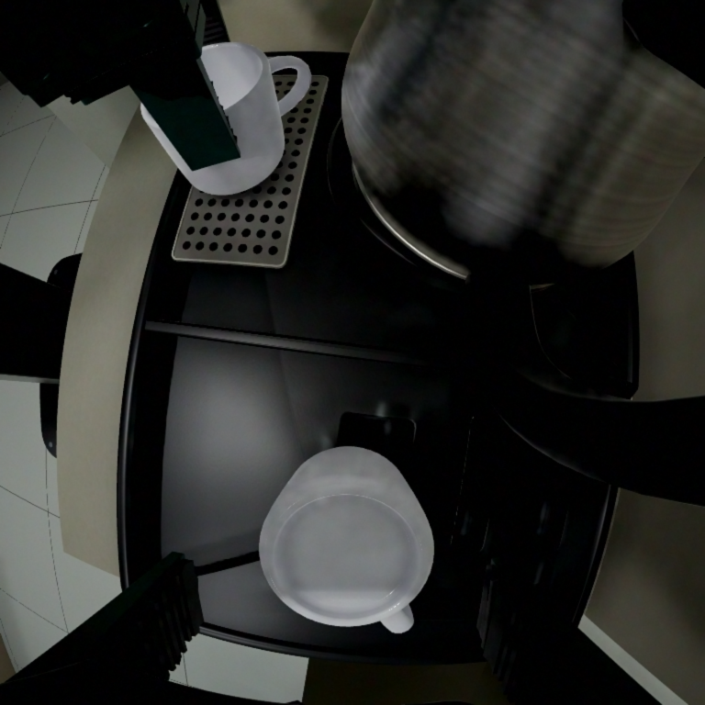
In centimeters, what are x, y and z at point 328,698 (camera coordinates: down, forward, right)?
(34.9, 24.5, -2.5)

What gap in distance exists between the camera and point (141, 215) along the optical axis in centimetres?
22.1

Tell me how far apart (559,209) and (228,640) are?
264mm

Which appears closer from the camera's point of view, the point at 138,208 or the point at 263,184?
the point at 263,184

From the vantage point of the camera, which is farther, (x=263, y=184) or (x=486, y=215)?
(x=263, y=184)

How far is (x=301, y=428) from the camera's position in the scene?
178 mm

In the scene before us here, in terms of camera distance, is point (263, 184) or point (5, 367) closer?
point (263, 184)

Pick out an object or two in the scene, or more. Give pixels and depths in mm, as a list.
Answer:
- steel drip grate (210,218): 194 mm
- white cup (330,526): 117 mm

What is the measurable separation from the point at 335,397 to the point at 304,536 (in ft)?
0.254

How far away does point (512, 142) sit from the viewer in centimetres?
7.6

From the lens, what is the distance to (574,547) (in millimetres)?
170

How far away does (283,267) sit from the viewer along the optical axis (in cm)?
18.8

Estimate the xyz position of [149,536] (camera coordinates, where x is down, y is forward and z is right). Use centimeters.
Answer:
(12.4, 19.4, -13.7)

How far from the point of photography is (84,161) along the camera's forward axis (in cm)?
110.2

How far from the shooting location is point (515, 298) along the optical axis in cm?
14.0

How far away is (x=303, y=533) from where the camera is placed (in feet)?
0.381

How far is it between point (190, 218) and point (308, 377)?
118 mm
